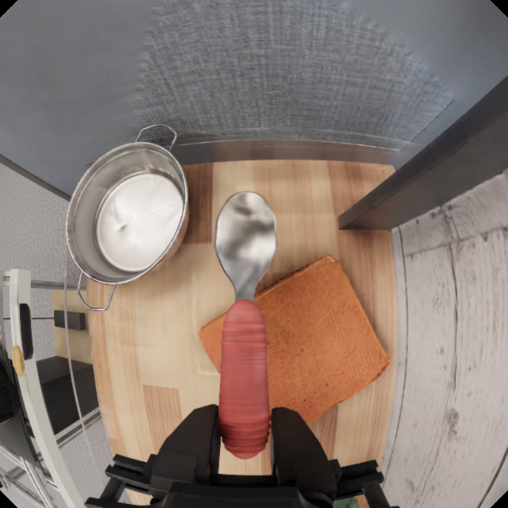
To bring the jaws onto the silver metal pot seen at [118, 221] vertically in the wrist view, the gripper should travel 103 millimeters up.
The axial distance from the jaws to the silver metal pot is 82 millimeters.
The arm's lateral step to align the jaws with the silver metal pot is 106 millimeters left.
